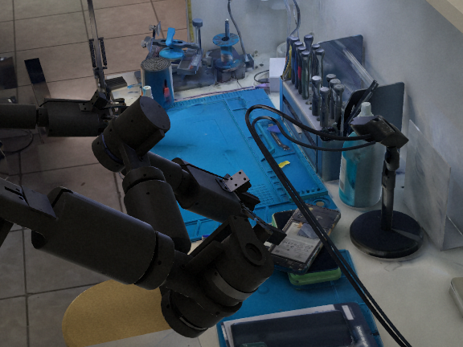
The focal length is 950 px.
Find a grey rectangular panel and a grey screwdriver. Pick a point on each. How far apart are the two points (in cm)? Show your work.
Grey rectangular panel: pixel (426, 209), depth ≈ 155.9 cm
Grey screwdriver: pixel (339, 91), depth ≈ 166.6 cm
Gap in the image plane ≈ 23.6 cm
Depth gap = 166.6 - 155.9 = 10.7 cm
Total distance = sqrt(gap in the image plane^2 + depth gap^2) = sqrt(23.6^2 + 10.7^2) = 25.9 cm
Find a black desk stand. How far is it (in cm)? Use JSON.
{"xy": [364, 234], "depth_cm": 156.1}
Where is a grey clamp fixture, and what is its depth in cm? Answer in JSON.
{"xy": [194, 53], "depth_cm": 204.6}
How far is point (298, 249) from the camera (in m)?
1.521
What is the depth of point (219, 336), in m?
1.414
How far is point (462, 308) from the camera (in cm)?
140.1
